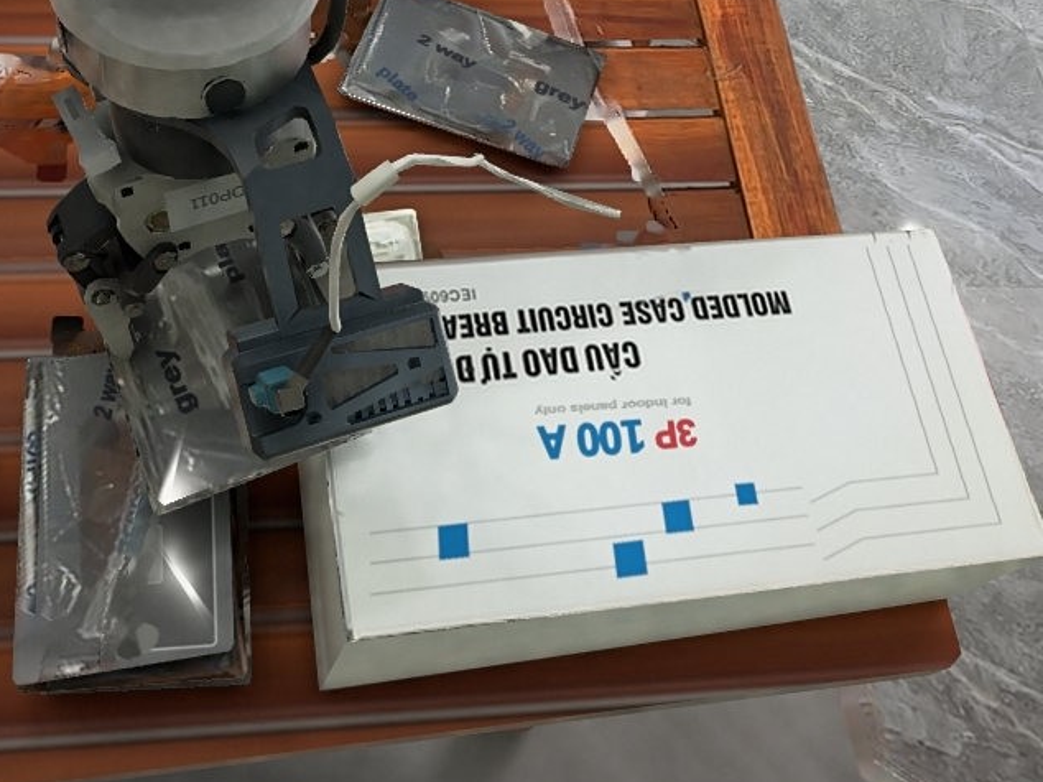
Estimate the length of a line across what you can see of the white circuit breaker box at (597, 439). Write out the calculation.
Physical span: about 30.5 cm
Opposite edges: (299, 484), (990, 381)
Apparent span = sqrt((990 - 299)^2 + (484 - 381)^2) = 699 px
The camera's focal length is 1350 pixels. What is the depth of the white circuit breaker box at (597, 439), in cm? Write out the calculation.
Distance from the camera = focal length * physical span / apparent span = 1350 * 30.5 / 699 = 58.9 cm
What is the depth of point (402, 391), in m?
0.412
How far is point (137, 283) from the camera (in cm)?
46.8
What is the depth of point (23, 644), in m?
0.516
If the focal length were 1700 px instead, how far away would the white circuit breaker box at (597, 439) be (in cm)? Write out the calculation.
Distance from the camera = focal length * physical span / apparent span = 1700 * 30.5 / 699 = 74.2 cm
